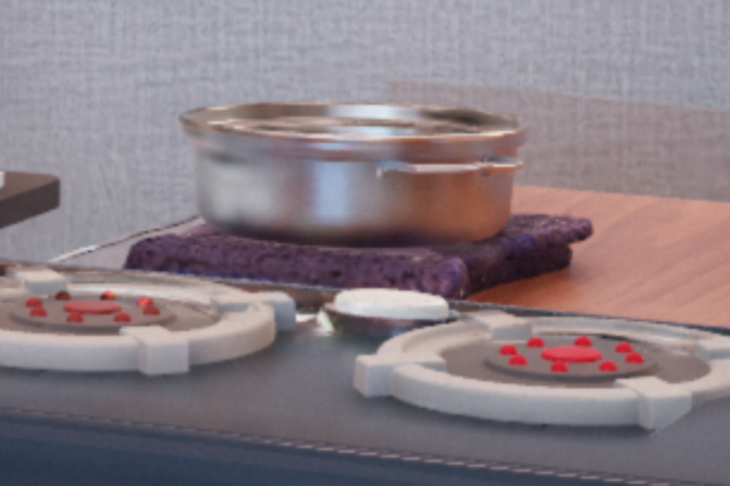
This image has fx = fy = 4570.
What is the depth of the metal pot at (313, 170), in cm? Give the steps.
Real span: about 8.9 cm
Opposite edges: (195, 175), (514, 175)
Span in the image = 514 - 195 = 319 px
Distance = focal length * real span / span in the image = 4570 * 8.9 / 319 = 127.5 cm
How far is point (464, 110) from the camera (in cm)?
131.8
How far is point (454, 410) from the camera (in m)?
0.930
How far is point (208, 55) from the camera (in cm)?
162.7
